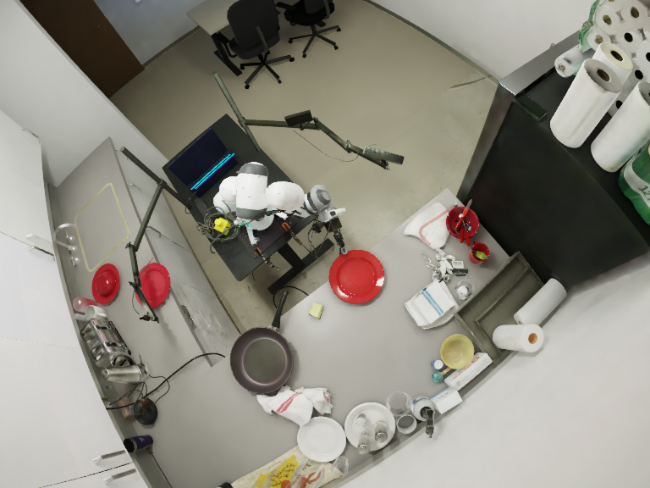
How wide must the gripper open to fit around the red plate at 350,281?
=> 0.8 feet
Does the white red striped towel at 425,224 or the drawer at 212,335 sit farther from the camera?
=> the drawer
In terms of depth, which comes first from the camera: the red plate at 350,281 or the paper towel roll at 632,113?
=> the paper towel roll
